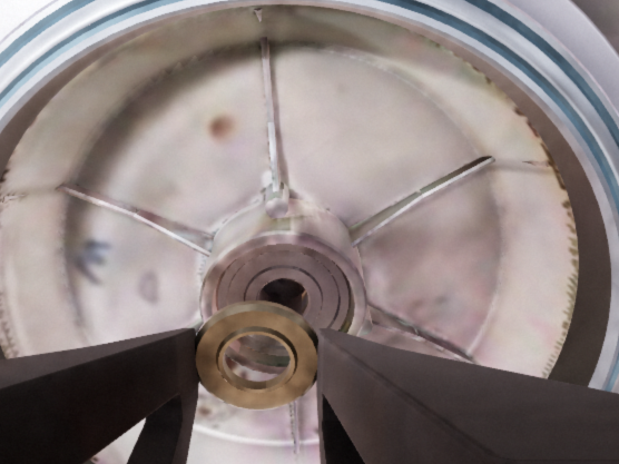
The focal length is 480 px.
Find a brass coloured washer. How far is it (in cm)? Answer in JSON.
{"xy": [261, 321], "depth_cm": 9.1}
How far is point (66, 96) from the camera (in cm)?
9.0
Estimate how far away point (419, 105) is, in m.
0.108
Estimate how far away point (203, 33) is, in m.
0.091
